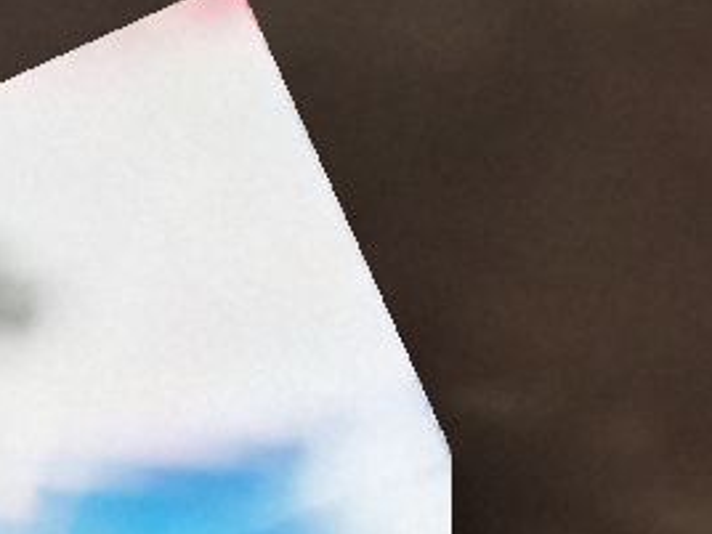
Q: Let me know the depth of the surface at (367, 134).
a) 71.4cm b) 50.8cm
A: b
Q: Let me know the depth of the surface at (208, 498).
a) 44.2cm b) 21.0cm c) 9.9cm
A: a
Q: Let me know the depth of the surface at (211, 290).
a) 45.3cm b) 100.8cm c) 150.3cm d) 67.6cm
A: a
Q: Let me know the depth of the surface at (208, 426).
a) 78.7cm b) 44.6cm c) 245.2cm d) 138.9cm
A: b
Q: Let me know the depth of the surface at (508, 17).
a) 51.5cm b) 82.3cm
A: a
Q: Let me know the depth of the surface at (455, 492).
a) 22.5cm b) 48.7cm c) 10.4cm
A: b
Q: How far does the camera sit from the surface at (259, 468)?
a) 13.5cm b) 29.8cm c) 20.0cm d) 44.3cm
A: d
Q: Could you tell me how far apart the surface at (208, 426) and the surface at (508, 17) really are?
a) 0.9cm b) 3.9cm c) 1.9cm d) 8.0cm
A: d
